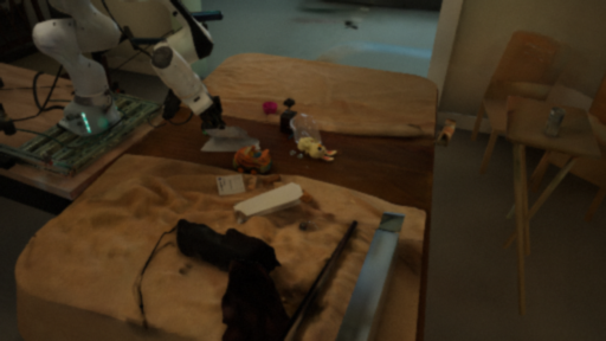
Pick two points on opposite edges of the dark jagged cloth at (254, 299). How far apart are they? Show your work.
Actual size: about 13.2 cm
Edge pixels: (221, 299), (280, 299)
Apparent size = 280 - 221 = 59 px
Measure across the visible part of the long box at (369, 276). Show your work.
Actual size: about 7.3 cm
Edge pixels: (359, 273), (389, 284)
Apparent size = sqrt((389 - 359)^2 + (284 - 273)^2) = 32 px
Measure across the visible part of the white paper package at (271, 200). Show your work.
Actual size: about 19.5 cm
Edge pixels: (235, 213), (301, 191)
Apparent size = sqrt((301 - 235)^2 + (213 - 191)^2) = 70 px
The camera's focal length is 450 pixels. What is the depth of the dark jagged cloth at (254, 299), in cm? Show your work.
Depth = focal length * actual size / apparent size = 450 * 13.2 / 59 = 100.7 cm
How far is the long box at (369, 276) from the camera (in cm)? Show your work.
Depth = focal length * actual size / apparent size = 450 * 7.3 / 32 = 102.7 cm
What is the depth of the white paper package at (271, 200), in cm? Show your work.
Depth = focal length * actual size / apparent size = 450 * 19.5 / 70 = 125.4 cm
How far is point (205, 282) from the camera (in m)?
1.092
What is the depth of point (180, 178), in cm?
136.7
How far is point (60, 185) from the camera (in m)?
1.459
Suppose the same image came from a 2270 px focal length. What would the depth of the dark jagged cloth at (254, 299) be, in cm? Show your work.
Depth = focal length * actual size / apparent size = 2270 * 13.2 / 59 = 507.9 cm
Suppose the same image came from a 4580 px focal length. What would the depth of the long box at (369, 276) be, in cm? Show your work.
Depth = focal length * actual size / apparent size = 4580 * 7.3 / 32 = 1044.8 cm
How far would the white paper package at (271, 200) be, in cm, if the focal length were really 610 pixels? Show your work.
Depth = focal length * actual size / apparent size = 610 * 19.5 / 70 = 169.9 cm
